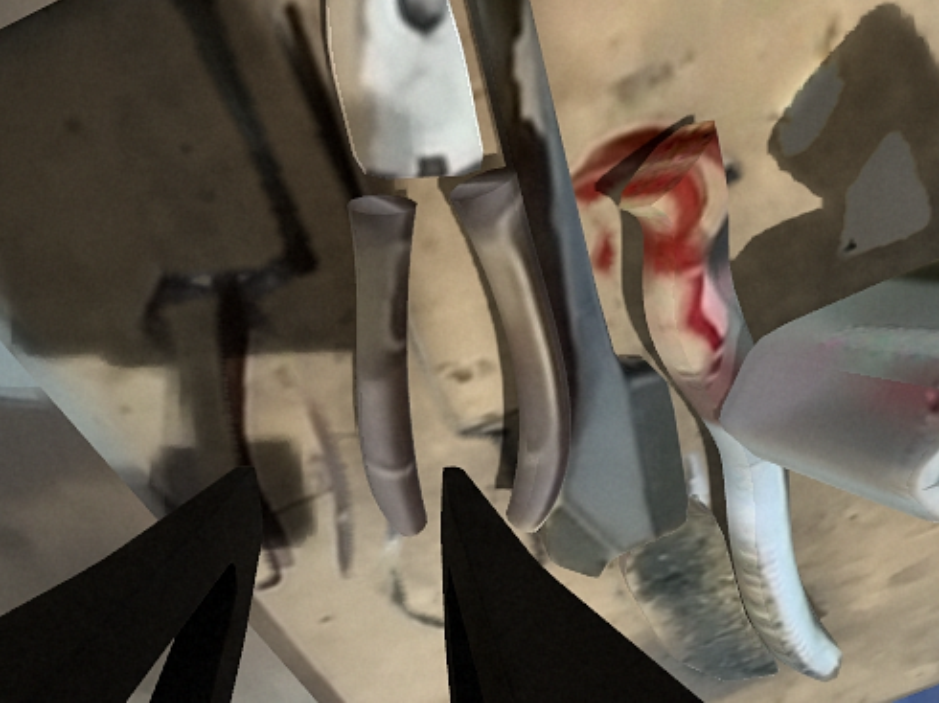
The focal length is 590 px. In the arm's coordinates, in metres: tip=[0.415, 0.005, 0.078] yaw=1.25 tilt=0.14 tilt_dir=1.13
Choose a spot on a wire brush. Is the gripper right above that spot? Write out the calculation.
Wire brush: at (687, 324)
Where the gripper would land: (335, 294)
Error right in the picture ≈ 0.098 m
Error up in the picture ≈ -0.005 m
Picture right, in the arm's axes = (cos(yaw), sin(yaw)) = (cos(1.25), sin(1.25)) = (0.315, 0.949)
Picture up, in the arm's axes = (-sin(yaw), cos(yaw)) = (-0.949, 0.315)
Move = error right × picture right + error up × picture up = 0.098 × (0.315, 0.949) + (-0.005) × (-0.949, 0.315) = (0.036, 0.091) m
Goal = tip + move = (0.415, 0.005) + (0.036, 0.091) = (0.451, 0.096) m
Length of the move = √(0.036² + 0.091²) = 0.098 m
Lined up (within 0.02 m)? 0.098 ≥ 0.02, so no
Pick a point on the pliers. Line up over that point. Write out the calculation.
Pliers: at (368, 39)
Where the gripper would land: (335, 294)
Error right in the picture ≈ 0.011 m
Error up in the picture ≈ 0.068 m
Picture right, in the arm's axes = (cos(yaw), sin(yaw)) = (cos(1.25), sin(1.25)) = (0.315, 0.949)
Picture up, in the arm's axes = (-sin(yaw), cos(yaw)) = (-0.949, 0.315)
Move = error right × picture right + error up × picture up = 0.011 × (0.315, 0.949) + 0.068 × (-0.949, 0.315) = (-0.061, 0.032) m
Goal = tip + move = (0.415, 0.005) + (-0.061, 0.032) = (0.354, 0.037) m
Length of the move = √((-0.061)² + 0.032²) = 0.069 m
Already lined up (within 0.02 m)? 0.069 ≥ 0.02, so no
